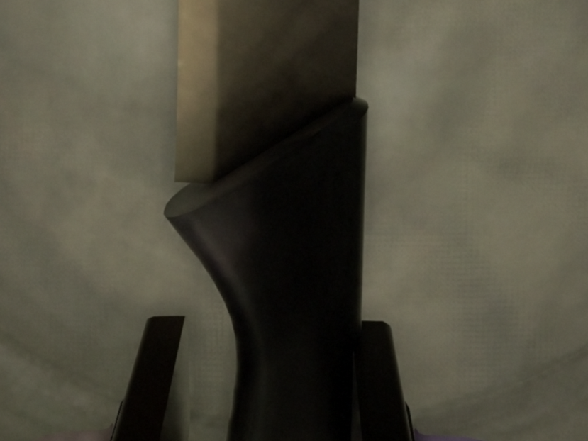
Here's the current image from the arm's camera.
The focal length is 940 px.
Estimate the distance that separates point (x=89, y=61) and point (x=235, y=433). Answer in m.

approx 0.071 m

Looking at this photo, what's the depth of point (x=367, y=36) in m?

It's roughly 0.165 m from the lens.

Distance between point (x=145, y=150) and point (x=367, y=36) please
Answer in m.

I'd say 0.046 m.

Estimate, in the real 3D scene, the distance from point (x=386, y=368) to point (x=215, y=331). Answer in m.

Straight line: 0.065 m.

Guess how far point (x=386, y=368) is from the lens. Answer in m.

I'd estimate 0.132 m.

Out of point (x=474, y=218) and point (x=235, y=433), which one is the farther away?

point (x=474, y=218)

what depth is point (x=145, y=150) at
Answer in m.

Somewhere near 0.174 m.

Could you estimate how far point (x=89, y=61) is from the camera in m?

It's roughly 0.167 m from the lens.

